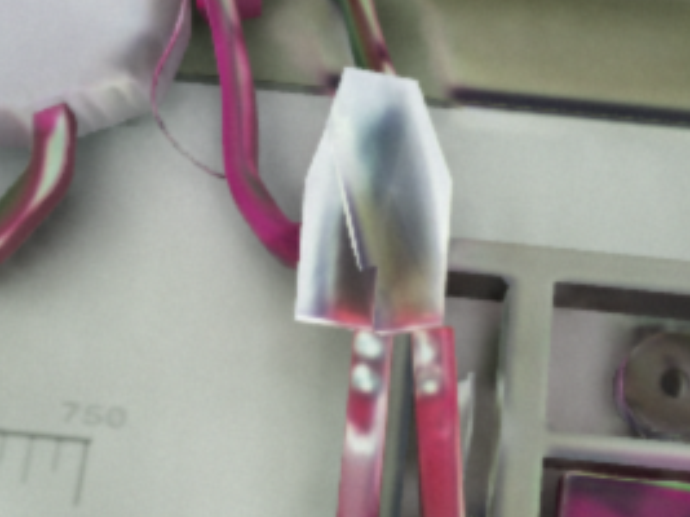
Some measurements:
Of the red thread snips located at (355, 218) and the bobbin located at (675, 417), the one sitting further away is the bobbin.
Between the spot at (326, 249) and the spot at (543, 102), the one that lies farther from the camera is the spot at (543, 102).
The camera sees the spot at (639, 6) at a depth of 18.2 cm.
